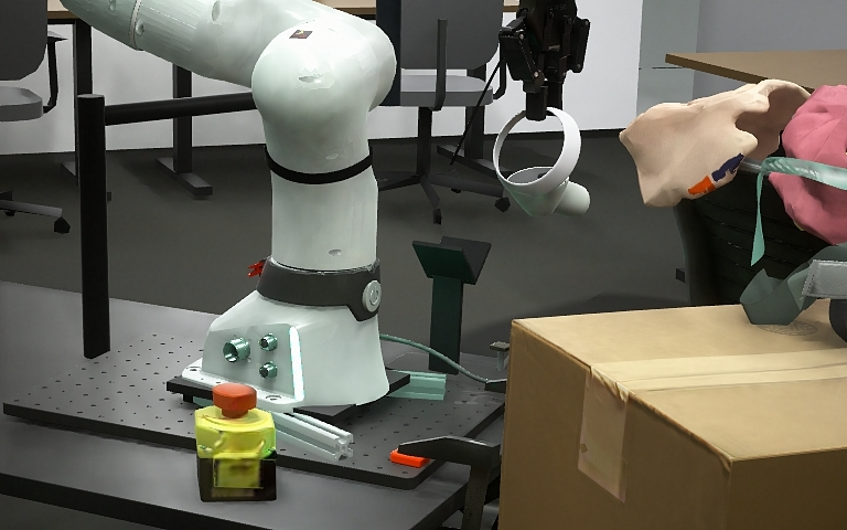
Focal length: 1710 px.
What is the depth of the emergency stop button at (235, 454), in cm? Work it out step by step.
Physical span ≈ 11.1 cm
Edges: (234, 383), (236, 501)
Span in the image = √((236 - 234)² + (501 - 383)²) = 118 px
Depth = focal length × physical span / span in the image = 1710 × 11.1 / 118 = 160.9 cm
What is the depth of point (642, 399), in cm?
124.8
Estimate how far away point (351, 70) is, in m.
1.635
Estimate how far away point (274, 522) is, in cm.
155.1
